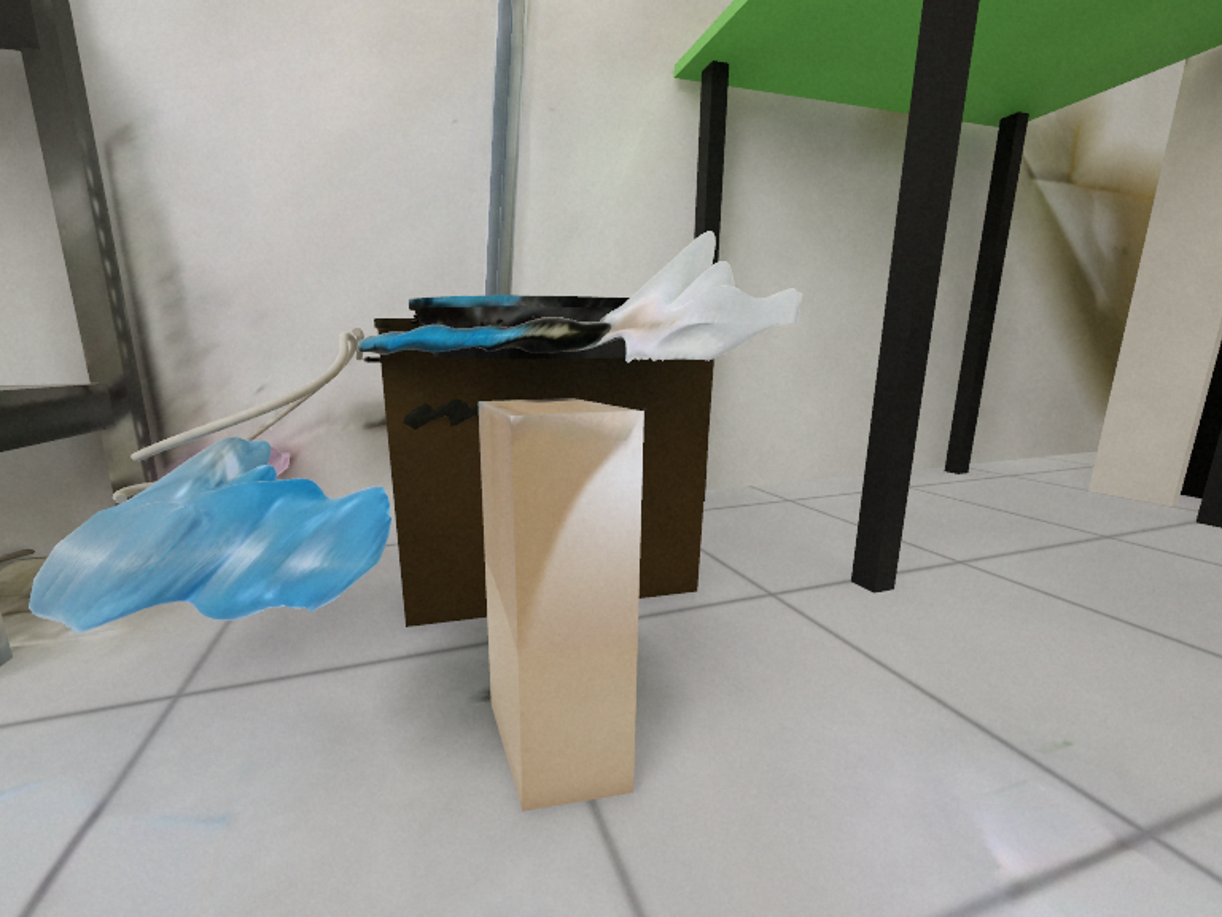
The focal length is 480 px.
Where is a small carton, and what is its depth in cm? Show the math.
Position in the image: (570, 626)
Edge pixels: (561, 398), (561, 805)
Apparent size = 805 - 398 = 407 px
Real size ≈ 24.6 cm
Depth = focal length · real size / apparent size = 480 · 24.6 / 407 = 29.0 cm
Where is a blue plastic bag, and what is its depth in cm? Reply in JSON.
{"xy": [212, 505], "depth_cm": 33.6}
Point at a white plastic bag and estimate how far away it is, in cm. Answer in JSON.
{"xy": [680, 316], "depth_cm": 27.6}
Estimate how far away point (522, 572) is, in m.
0.257
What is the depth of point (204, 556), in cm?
32.5
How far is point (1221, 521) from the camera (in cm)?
72.4
